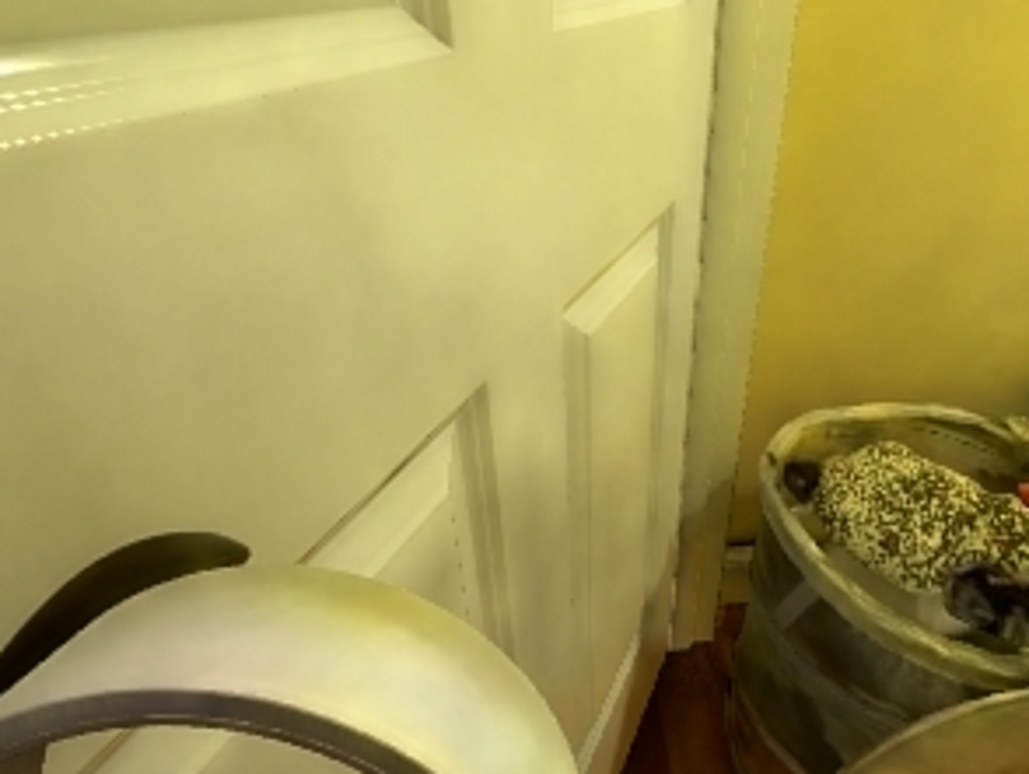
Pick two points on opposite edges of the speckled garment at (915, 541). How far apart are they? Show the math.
True span ≈ 16.6 cm
Endpoints: (896, 584), (950, 469)
Span in the image = √((950 − 896)² + (584 − 469)²) = 127 px
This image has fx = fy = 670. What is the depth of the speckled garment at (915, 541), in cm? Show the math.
Depth = focal length × true span / span in the image = 670 × 16.6 / 127 = 87.6 cm
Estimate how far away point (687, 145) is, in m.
0.66
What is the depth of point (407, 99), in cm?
27.5
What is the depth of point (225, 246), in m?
0.21
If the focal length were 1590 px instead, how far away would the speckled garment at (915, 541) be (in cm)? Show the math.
Depth = focal length × true span / span in the image = 1590 × 16.6 / 127 = 207.8 cm
